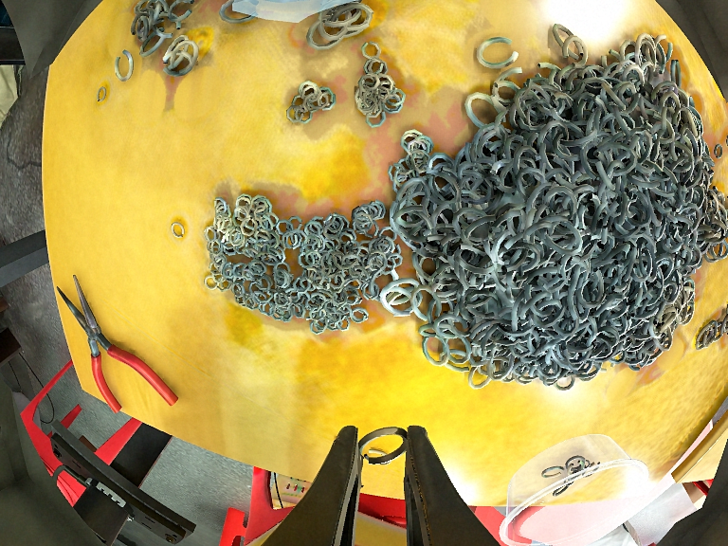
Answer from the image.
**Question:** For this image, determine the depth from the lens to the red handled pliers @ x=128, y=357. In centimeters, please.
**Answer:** 19.1 centimeters.

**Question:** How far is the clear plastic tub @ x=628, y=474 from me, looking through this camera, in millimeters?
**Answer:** 170 millimeters.

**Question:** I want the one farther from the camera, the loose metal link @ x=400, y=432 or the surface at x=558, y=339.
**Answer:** The surface at x=558, y=339.

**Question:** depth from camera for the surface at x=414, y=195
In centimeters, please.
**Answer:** 13.9 centimeters.

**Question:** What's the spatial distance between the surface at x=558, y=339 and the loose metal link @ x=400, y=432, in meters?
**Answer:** 0.088 meters.

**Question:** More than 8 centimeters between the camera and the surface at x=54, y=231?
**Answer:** Yes.

